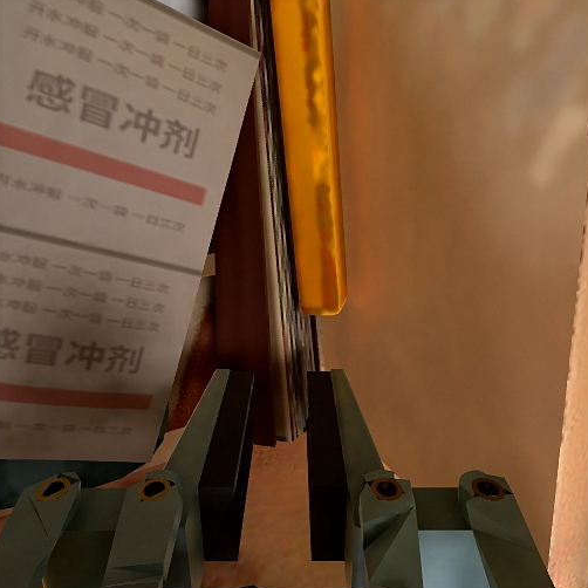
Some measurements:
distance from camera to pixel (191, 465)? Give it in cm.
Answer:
9.8 centimetres
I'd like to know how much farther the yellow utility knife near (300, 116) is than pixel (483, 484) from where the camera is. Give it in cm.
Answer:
4.4 centimetres
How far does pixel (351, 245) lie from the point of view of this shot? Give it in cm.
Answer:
15.6 centimetres
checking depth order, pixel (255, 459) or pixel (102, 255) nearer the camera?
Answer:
pixel (102, 255)
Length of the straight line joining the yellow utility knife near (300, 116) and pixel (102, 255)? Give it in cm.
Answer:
7.0 centimetres
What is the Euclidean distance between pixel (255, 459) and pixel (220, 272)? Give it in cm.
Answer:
7.8 centimetres
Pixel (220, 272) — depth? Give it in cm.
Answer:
15.0 centimetres
